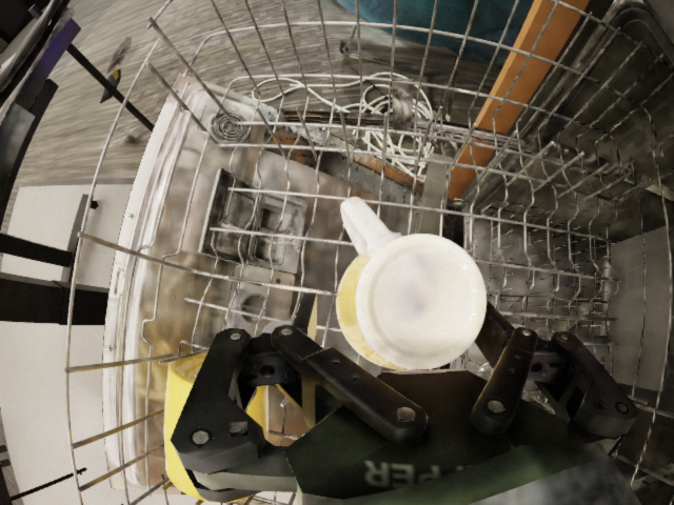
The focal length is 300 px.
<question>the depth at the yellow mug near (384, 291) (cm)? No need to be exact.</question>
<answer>Approximately 13 cm.</answer>
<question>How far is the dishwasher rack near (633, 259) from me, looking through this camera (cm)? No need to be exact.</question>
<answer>Depth: 21 cm.</answer>
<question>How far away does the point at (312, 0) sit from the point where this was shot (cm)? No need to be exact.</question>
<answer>About 113 cm from the camera.</answer>
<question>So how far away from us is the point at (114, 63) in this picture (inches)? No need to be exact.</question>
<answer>It's 12 in away.</answer>
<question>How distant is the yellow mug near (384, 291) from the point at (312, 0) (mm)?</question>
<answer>My estimate is 1650 mm.</answer>
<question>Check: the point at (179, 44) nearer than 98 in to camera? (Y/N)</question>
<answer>Y.</answer>
